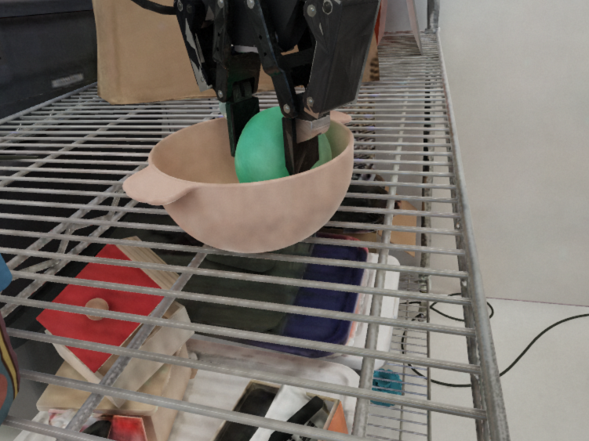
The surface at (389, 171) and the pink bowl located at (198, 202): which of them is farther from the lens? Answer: the surface at (389, 171)
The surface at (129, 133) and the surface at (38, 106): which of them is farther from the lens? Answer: the surface at (38, 106)
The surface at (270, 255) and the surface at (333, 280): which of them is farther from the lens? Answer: the surface at (333, 280)
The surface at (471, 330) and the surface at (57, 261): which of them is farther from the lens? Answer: the surface at (57, 261)
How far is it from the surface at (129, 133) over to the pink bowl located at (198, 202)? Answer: approximately 30.1 cm
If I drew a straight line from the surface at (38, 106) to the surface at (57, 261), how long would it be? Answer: approximately 39.9 cm
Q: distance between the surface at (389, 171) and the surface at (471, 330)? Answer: approximately 16.7 cm
